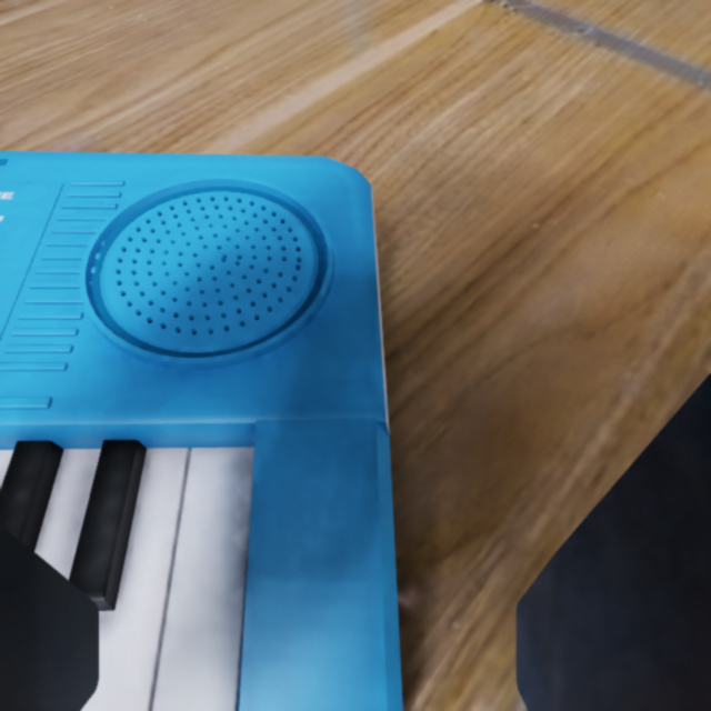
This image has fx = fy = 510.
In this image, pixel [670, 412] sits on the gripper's right.
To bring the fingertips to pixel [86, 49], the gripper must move 13.8 cm to the left, 20.5 cm up and 20.4 cm forward.
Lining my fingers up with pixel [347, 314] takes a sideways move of 0.5 cm to the right.
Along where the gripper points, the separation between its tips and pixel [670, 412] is 10.1 cm.
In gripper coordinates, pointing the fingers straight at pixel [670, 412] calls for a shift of 11.3 cm to the right and 2.1 cm up.
